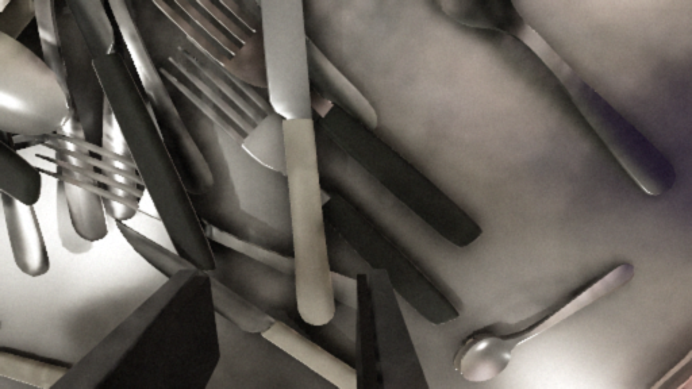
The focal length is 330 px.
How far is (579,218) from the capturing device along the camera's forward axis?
17.0 cm

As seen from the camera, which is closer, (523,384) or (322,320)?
(322,320)

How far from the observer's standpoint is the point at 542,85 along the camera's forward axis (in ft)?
0.495

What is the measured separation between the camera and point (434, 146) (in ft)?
0.518

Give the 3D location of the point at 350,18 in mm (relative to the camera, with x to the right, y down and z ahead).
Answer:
(2, -76, 142)

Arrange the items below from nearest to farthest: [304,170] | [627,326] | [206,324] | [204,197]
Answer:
[206,324] < [304,170] < [204,197] < [627,326]

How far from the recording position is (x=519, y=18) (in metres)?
0.134

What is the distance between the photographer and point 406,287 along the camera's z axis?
170 mm

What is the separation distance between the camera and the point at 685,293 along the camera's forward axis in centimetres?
18.4

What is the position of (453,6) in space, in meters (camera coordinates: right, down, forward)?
(0.045, -0.080, 0.138)

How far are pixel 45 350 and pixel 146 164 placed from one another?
0.143 m

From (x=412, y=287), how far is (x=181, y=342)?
129mm

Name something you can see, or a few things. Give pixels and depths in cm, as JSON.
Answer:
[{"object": "metal utensil", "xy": [502, 15], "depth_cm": 13.6}, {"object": "black handled fork", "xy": [368, 250], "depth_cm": 16.3}, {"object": "silver teaspoon", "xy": [481, 361], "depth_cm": 18.2}, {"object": "beige handled knife", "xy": [312, 305], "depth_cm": 16.6}, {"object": "black handled knife", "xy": [102, 38], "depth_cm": 12.4}]

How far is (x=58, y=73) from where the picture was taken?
0.432 feet

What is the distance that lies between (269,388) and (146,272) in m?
0.099

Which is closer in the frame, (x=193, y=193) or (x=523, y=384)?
(x=193, y=193)

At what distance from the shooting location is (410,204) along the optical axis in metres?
0.154

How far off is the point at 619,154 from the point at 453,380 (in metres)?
0.153
